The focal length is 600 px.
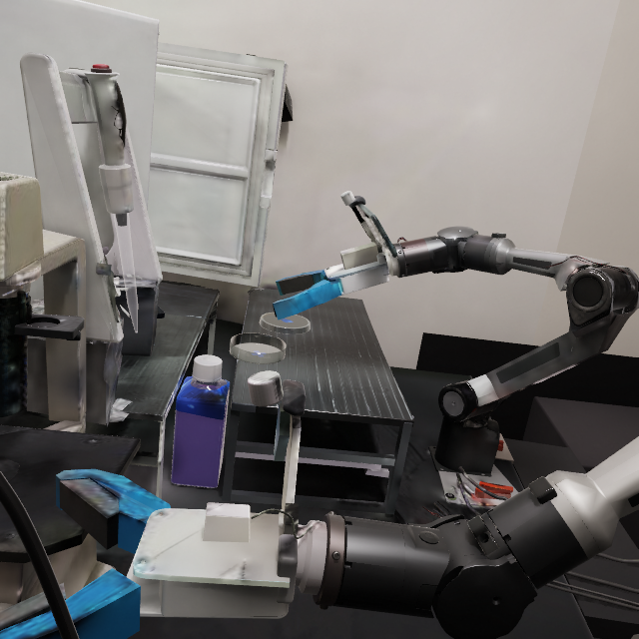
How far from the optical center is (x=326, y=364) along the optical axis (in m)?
0.968

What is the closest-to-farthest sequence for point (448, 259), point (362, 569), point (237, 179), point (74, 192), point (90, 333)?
point (362, 569)
point (74, 192)
point (90, 333)
point (448, 259)
point (237, 179)

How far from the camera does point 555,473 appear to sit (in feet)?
1.352

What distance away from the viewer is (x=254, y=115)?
112.8 centimetres

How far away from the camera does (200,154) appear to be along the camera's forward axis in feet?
3.809

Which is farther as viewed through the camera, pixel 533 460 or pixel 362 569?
pixel 533 460

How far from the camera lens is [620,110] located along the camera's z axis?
50.37 inches

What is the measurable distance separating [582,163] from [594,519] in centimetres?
111.1

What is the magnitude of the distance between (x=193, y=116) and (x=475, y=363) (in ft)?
2.742

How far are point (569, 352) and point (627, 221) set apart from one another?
2.193 ft

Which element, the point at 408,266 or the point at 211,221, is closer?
the point at 408,266

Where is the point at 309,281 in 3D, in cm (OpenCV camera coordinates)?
(-1.8, -6.5, 102.0)

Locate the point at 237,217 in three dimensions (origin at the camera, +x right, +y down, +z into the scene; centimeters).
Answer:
(-16.2, -20.2, 118.9)

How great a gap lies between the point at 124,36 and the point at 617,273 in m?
0.748

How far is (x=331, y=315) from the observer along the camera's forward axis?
1.230 m

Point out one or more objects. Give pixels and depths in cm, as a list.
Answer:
- white pipette (122,194): 72.9 cm
- white bottle cap (212,366): 82.5 cm
- clear petri dish (256,350): 97.8 cm
- blue-purple bottle (213,398): 82.8 cm

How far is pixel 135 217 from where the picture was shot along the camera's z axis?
869 millimetres

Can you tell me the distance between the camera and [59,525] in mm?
488
